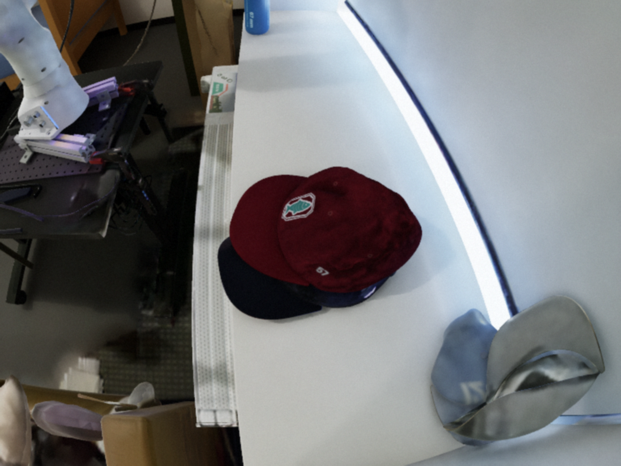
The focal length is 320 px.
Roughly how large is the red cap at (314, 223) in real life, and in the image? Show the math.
Actual size ≈ 28.1 cm
Opposite edges: (236, 205), (417, 248)
Size in pixels = √((417 - 236)² + (248 - 205)²) = 186 px
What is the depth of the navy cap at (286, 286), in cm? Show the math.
Actual size ≈ 21.9 cm
Opposite edges: (219, 272), (362, 302)
Size in pixels = √((362 - 219)² + (302 - 272)²) = 146 px
Distance from the camera = focal length · actual size / size in pixels = 320 · 21.9 / 146 = 48.0 cm
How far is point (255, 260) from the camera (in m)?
0.445
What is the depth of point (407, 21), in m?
0.574
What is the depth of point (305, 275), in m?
0.438
